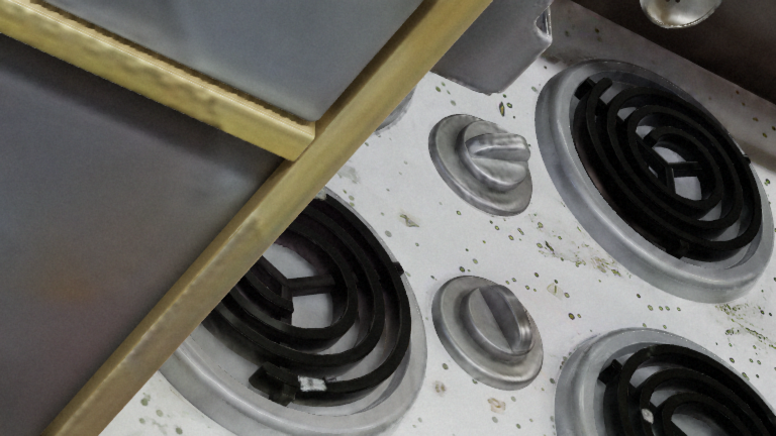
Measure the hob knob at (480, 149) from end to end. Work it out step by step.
Physical span ≈ 3.5 cm
Edges: (456, 138), (527, 172)
Span in the image = √((527 - 456)² + (172 - 138)²) = 79 px
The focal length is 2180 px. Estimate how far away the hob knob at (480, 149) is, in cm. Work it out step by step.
Depth = focal length × physical span / span in the image = 2180 × 3.5 / 79 = 96.6 cm
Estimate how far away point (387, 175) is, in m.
0.917
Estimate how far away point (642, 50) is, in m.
1.090
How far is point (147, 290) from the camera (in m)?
0.662
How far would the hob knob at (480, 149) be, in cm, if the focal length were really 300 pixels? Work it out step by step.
Depth = focal length × physical span / span in the image = 300 × 3.5 / 79 = 13.3 cm
